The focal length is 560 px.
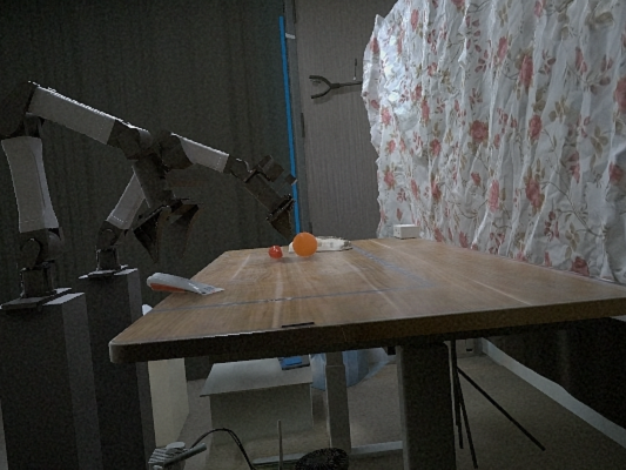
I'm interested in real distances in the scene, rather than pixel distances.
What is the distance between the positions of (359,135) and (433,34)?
1.870 m

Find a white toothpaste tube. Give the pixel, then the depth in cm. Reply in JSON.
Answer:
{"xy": [170, 282], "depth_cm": 113.1}

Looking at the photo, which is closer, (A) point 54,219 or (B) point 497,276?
(B) point 497,276

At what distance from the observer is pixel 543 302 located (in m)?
0.758

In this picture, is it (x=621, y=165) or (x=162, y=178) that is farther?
(x=162, y=178)

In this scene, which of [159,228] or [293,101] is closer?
[159,228]

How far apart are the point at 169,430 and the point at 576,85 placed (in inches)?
86.72

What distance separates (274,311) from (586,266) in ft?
1.861

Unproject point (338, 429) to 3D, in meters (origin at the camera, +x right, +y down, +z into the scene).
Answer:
(0.102, 0.766, 2.218)

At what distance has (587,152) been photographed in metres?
0.959

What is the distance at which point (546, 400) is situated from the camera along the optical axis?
2.689 metres

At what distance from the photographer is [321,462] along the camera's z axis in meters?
2.046

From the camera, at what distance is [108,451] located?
5.453 feet

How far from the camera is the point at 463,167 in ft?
4.928

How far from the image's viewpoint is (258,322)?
77.9 centimetres

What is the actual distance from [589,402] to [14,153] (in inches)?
51.02

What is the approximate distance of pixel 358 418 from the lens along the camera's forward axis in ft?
8.689

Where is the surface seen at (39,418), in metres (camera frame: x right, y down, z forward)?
(-0.558, 0.375, 1.150)
